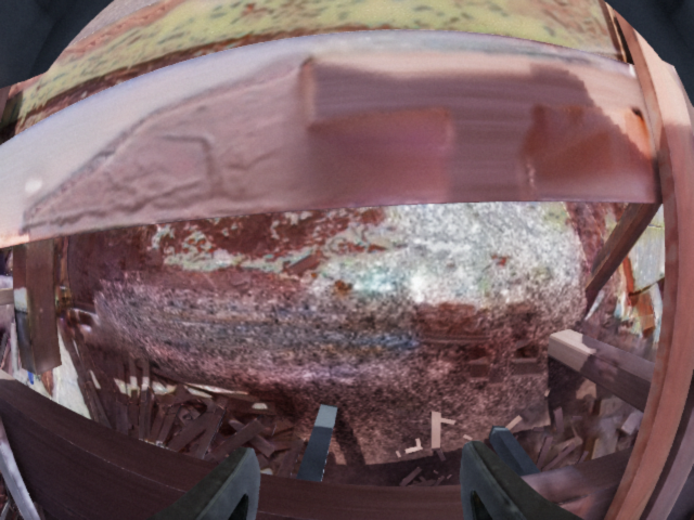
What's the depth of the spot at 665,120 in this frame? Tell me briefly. The spot at 665,120 sits about 121 millimeters away.
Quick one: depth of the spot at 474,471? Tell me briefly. I'd estimate 72 millimeters.
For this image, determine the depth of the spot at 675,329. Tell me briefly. Depth: 123 millimeters.
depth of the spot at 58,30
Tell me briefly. Depth: 9 millimeters.
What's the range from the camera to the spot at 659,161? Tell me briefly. 132 millimeters.
